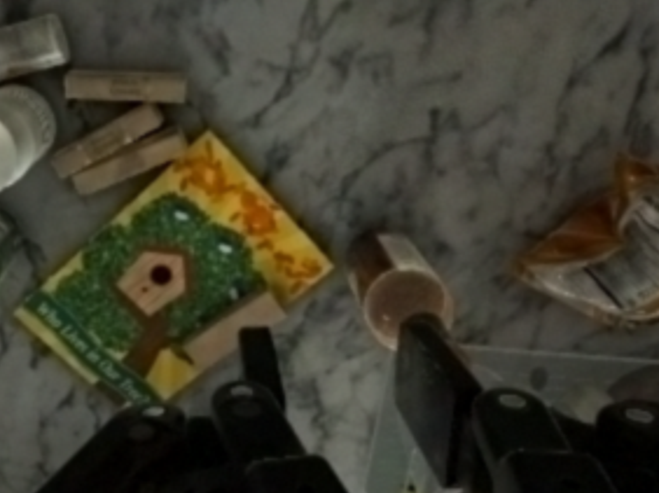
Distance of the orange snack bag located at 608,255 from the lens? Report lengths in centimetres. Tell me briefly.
Maybe 49.2 centimeters.
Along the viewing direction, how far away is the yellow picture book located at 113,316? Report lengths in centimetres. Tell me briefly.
Close to 48.9 centimeters.
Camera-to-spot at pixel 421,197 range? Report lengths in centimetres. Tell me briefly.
About 50.5 centimeters.
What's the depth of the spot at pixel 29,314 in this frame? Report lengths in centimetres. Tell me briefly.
Looks like 47.8 centimeters.
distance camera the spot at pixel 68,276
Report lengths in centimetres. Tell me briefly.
The spot at pixel 68,276 sits about 47.4 centimeters away.
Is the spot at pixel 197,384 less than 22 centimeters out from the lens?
no
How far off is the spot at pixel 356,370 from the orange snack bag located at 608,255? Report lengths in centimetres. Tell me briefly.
Estimated: 18.2 centimeters.
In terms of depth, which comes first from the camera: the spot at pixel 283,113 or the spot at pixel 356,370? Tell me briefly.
Going with the spot at pixel 283,113.
